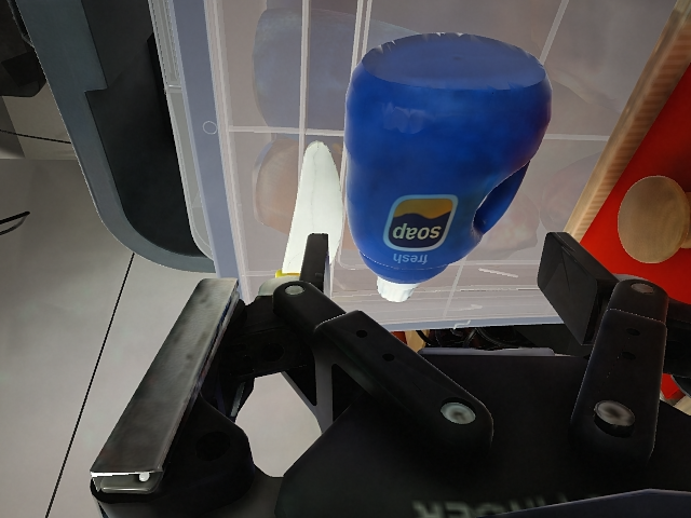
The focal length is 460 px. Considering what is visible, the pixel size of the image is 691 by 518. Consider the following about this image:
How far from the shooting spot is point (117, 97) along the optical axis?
11.10 inches

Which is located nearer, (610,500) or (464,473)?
(610,500)

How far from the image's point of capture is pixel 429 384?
0.264ft

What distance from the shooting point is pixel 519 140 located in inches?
5.73

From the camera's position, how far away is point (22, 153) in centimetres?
129.6

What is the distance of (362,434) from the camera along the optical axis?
0.263 ft

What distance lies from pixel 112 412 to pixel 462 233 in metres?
0.825

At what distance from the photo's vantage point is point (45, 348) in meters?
0.887

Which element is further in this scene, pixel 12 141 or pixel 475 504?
pixel 12 141

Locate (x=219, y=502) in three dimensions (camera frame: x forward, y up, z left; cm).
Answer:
(7.2, -3.9, 2.0)

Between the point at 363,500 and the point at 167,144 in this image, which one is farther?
the point at 167,144

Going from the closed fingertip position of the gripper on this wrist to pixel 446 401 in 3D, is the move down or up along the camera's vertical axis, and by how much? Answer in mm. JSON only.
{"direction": "down", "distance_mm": 28}

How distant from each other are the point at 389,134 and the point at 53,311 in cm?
102.9

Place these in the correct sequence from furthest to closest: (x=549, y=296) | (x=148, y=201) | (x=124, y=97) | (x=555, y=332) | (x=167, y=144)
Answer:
1. (x=555, y=332)
2. (x=167, y=144)
3. (x=148, y=201)
4. (x=124, y=97)
5. (x=549, y=296)

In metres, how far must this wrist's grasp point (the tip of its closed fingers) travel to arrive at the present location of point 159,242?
0.226

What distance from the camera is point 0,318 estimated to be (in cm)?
92.6

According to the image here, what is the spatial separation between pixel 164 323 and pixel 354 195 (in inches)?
34.61

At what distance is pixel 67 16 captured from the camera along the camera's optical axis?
0.710 feet

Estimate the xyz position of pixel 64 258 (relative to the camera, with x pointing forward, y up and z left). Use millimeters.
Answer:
(1054, 1, 650)

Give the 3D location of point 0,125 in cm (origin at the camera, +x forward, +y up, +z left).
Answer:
(123.2, 36.0, 93.2)

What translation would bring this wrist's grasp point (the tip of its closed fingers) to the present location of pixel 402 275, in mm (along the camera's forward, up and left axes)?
(26, -11, 8)

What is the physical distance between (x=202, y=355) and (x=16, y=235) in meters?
1.262

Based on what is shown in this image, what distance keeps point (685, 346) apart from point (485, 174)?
75 millimetres

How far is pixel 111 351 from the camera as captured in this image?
0.894 m

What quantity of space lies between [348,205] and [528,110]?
0.074 m

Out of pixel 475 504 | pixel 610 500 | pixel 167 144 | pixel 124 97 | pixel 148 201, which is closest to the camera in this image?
pixel 610 500

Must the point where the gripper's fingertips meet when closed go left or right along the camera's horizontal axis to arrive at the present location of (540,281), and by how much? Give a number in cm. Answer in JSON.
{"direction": "right", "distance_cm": 3.8}
